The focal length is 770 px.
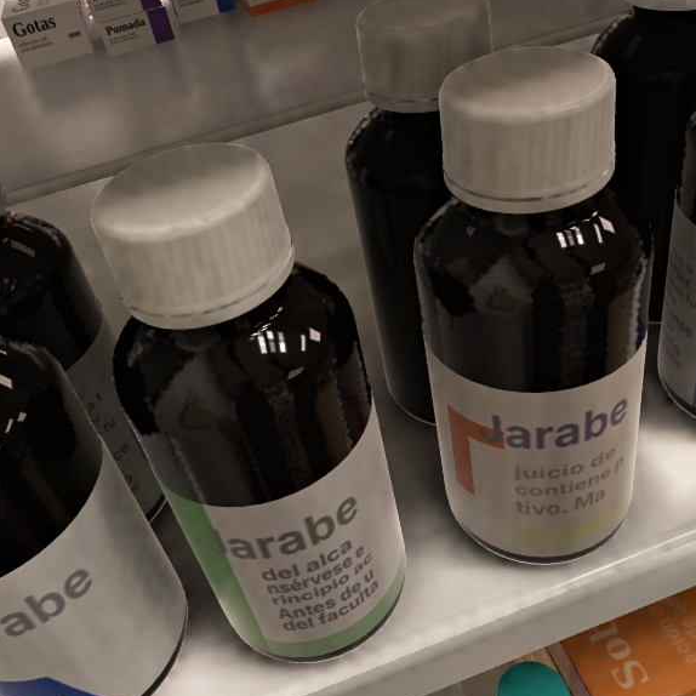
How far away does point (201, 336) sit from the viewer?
0.429 ft

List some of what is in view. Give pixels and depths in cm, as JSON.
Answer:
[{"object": "dark syrup bottle", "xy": [258, 466], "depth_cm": 13.7}]

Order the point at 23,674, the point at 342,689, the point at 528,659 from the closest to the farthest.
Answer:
the point at 23,674, the point at 342,689, the point at 528,659

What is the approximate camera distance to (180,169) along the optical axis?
130 millimetres

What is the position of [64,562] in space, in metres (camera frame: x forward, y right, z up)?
(0.149, -0.054, -0.041)

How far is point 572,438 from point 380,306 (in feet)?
0.23

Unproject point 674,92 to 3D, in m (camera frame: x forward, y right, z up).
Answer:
(0.197, 0.085, 0.067)

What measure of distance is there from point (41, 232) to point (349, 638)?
0.391ft

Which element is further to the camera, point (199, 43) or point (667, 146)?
point (199, 43)

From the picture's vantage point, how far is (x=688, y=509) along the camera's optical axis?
0.20 meters

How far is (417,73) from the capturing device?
166 mm

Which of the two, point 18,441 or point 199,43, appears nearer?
point 18,441

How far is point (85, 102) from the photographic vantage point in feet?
1.61

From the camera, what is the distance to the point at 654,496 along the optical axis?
20.4 cm

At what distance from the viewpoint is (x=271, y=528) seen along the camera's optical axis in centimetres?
14.8

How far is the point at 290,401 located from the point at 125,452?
0.302 ft

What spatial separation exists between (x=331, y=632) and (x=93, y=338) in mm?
90

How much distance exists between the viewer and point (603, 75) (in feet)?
0.42
